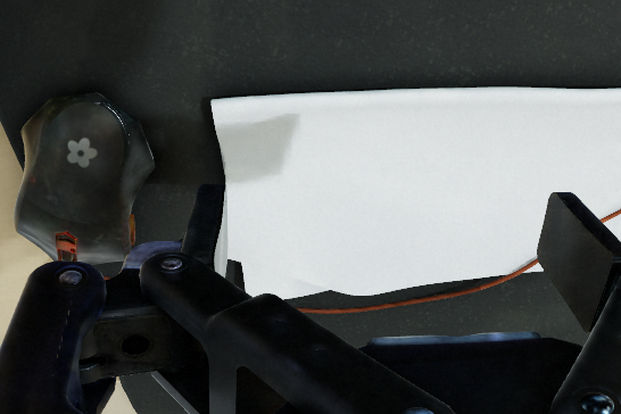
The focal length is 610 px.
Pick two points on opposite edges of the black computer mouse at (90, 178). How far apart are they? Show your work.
Real span ≈ 5.9 cm
Edges: (24, 173), (143, 183)
Span in pixels = √((143 − 24)² + (183 − 173)²) = 119 px
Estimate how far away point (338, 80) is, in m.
0.280
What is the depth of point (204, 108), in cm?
28.9
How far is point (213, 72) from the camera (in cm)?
27.7
